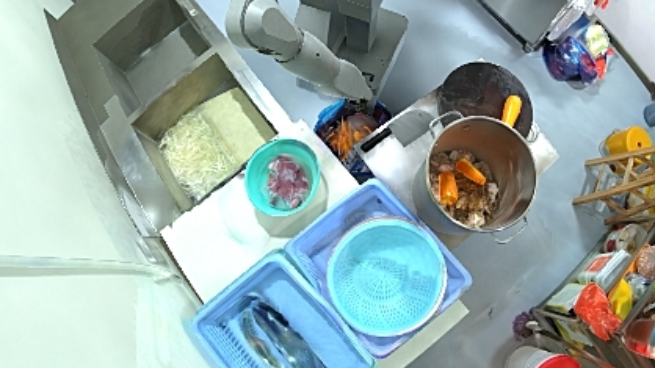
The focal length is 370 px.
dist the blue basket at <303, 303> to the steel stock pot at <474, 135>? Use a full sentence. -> A straight line from the blue basket at <303, 303> to the steel stock pot at <474, 135> would be 69.4 cm long.
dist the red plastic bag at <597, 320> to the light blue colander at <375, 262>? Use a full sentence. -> A straight line from the red plastic bag at <597, 320> to the light blue colander at <375, 262> would be 94.8 cm long.
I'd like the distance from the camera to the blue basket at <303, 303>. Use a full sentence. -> The blue basket at <303, 303> appears at a camera distance of 98.4 cm.
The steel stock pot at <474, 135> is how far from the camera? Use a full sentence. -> The depth of the steel stock pot at <474, 135> is 105.9 cm.
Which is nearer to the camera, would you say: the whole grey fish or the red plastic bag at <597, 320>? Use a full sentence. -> In this photo, of the whole grey fish and the red plastic bag at <597, 320>, the one closer to the camera is the whole grey fish.
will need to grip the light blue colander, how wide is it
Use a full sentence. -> Edge to edge, the light blue colander spans 31.9 cm.
